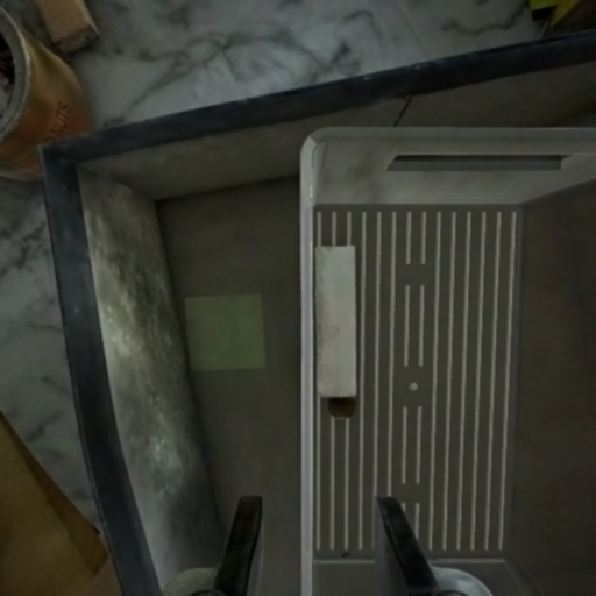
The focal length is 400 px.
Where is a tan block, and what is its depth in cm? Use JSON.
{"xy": [75, 30], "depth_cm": 23.9}
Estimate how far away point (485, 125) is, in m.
0.223
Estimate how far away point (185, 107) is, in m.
0.257
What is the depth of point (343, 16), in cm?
25.2
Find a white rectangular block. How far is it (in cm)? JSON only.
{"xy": [340, 342], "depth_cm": 24.6}
